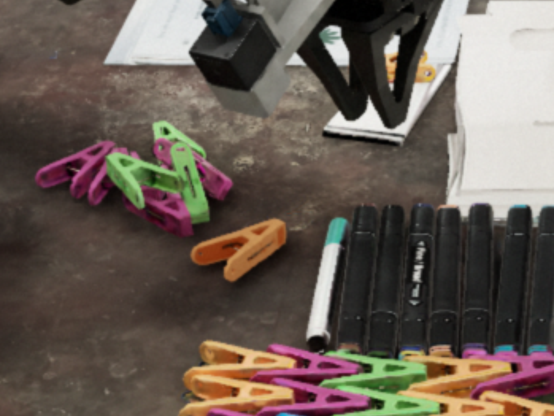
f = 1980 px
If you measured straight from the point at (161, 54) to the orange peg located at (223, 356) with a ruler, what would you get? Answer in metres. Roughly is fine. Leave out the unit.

0.39

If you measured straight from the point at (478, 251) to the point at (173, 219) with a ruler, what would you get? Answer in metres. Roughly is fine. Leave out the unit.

0.18

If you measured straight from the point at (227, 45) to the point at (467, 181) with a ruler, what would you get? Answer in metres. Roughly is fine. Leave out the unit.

0.24

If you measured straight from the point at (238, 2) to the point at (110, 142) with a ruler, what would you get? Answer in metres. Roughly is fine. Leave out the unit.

0.27

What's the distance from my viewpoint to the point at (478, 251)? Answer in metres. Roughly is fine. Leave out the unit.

1.08

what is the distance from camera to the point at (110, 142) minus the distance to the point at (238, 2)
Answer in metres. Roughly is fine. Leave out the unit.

0.24

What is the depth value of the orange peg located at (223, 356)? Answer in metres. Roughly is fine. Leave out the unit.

1.02

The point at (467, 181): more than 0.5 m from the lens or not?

Yes

